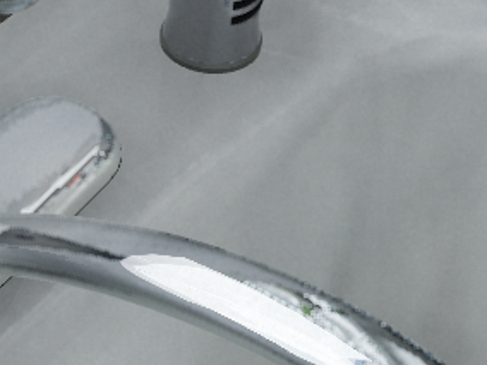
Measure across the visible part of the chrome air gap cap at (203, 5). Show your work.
True size ≈ 3.9 cm
Opposite edges: (168, 3), (260, 10)
Size in pixels = √((260 − 168)² + (10 − 3)²) = 92 px
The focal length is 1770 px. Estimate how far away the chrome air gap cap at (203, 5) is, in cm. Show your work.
Distance = focal length × true size ÷ size in pixels = 1770 × 3.9 ÷ 92 = 75.0 cm
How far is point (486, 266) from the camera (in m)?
0.828
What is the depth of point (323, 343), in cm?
45.4
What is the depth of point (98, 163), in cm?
70.5
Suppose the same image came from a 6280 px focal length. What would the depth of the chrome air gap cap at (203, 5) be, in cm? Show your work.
Distance = focal length × true size ÷ size in pixels = 6280 × 3.9 ÷ 92 = 266.2 cm
